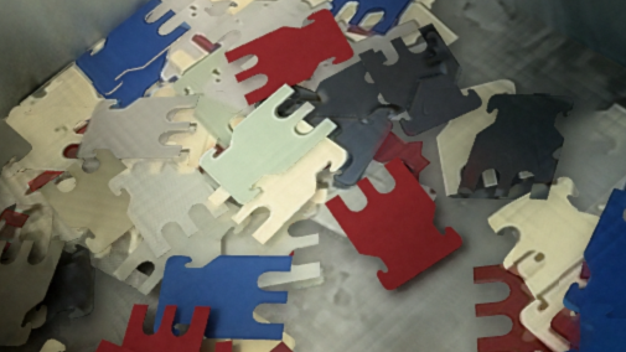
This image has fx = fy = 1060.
Q: Is the point at (161, 17) nearer to the camera than the cream plate near (284, 198), or the other way round?
A: cream plate near (284, 198)
Q: Along the viewing direction, how far away is the point at (376, 233), in centimetres? A rough figure will do. Digits only.
A: 64
Q: How far off is the pale green plate near (253, 146) from the point at (295, 155), in centimetres? A rough figure will do. Digits only.
A: 3
Q: What's the camera's distance to the pale green plate near (253, 146), in centimetres? A rough figure will do. Digits only.
A: 69
Q: What distance is the point at (611, 133) from the camera at, in centimetres? A rough figure will do. Digits only.
A: 63
Q: Which is nearest the camera out of the point at (342, 8) and the point at (255, 291)?
A: point at (255, 291)
Q: Quick check: how far is the point at (5, 241) from the cream plate near (284, 198), in centimetres? A rough figure will do. Digits only.
A: 19
Q: What's the z-distance of the point at (295, 155) from the camera, in centimetres? A rough figure will do. Digits only.
A: 68
